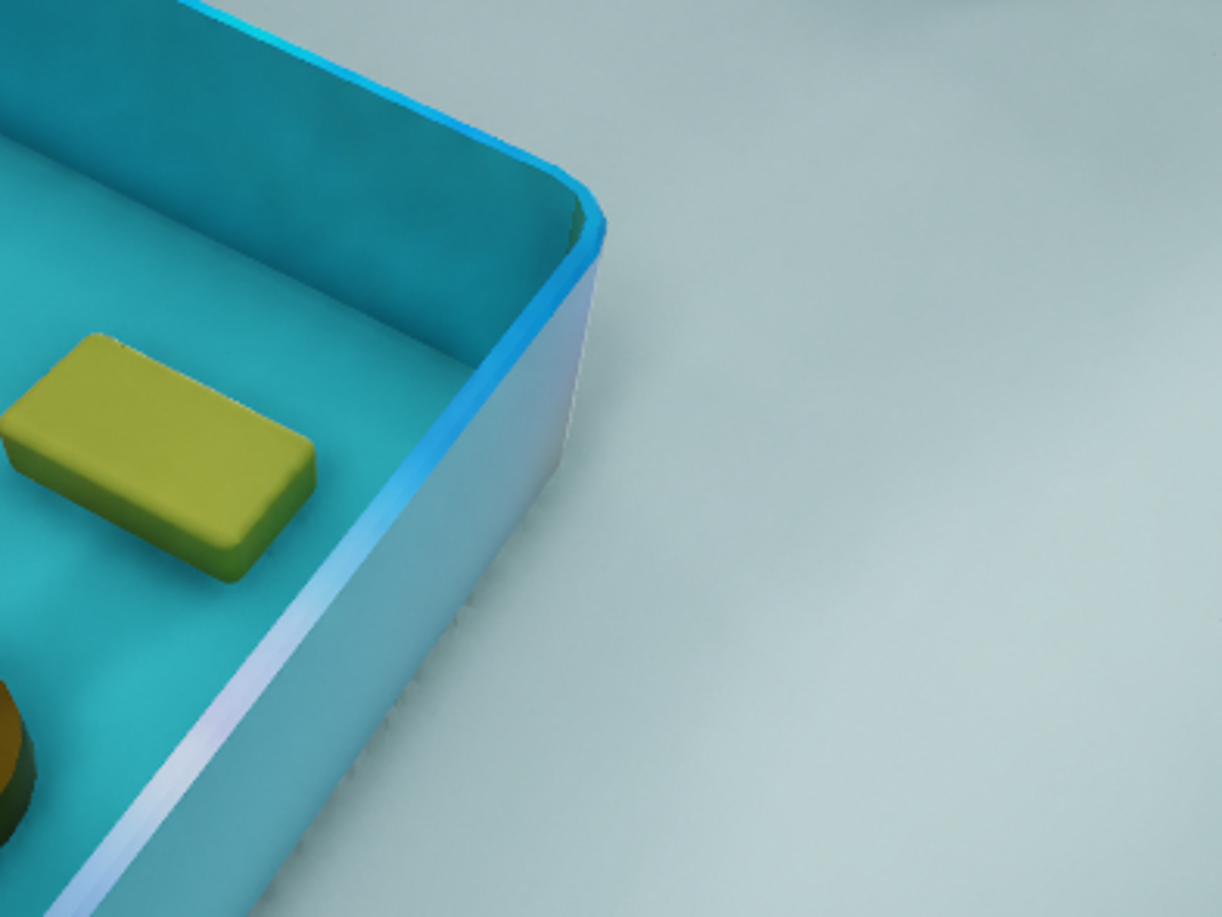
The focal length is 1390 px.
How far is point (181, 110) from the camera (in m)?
0.215
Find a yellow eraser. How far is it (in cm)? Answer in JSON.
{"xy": [178, 467], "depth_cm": 19.4}
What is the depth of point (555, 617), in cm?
20.7
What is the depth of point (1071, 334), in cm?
26.1
